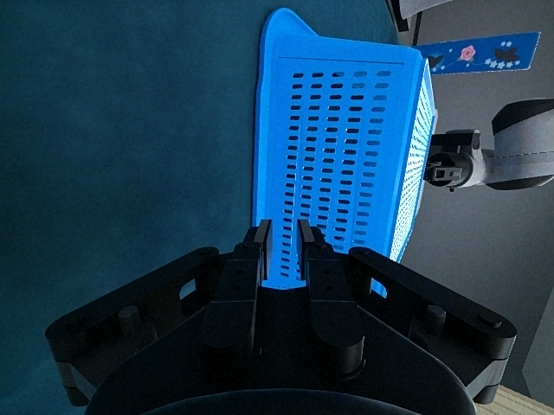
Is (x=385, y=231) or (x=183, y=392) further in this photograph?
(x=385, y=231)

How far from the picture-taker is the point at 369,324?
6.8cm

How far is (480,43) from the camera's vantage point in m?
0.370

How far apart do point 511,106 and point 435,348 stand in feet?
2.111

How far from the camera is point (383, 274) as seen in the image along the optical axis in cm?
9.0

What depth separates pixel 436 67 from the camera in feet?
1.352

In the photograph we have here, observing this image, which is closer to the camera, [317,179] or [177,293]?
[177,293]

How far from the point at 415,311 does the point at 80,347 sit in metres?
0.100

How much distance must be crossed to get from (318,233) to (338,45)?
0.133m

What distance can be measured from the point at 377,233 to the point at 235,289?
0.137 meters

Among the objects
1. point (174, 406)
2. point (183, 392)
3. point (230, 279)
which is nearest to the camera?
point (174, 406)

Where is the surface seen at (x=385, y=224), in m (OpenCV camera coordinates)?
(0.081, 0.013, 0.178)

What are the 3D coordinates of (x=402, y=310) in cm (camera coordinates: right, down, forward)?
(4.5, 3.7, 8.5)

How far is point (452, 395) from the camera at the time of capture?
4.9 cm

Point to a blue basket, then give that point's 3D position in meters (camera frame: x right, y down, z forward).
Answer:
(389, 217), at (0.084, 0.007, 0.177)

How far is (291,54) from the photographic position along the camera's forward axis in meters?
0.180

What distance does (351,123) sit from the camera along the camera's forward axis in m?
0.170

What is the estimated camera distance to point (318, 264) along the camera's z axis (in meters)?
0.088
